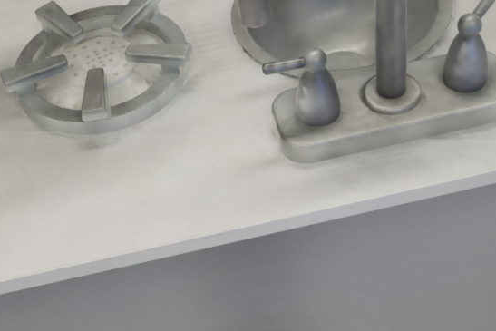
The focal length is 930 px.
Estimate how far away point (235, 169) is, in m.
0.61
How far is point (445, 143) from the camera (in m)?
0.60
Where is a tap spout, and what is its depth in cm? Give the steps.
Location: (392, 73)
Edges: (375, 49), (407, 49)
Size in pixels = 407 − 375 = 32 px
True size ≈ 1.9 cm
Distance from the camera = focal length × true size / size in pixels = 930 × 1.9 / 32 = 55.2 cm
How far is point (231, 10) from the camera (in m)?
0.72
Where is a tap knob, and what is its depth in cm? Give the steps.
Location: (471, 51)
Edges: (463, 93), (470, 12)
Size in pixels = √((470 − 463)² + (93 − 12)²) = 81 px
True size ≈ 5.4 cm
Distance from the camera = focal length × true size / size in pixels = 930 × 5.4 / 81 = 62.0 cm
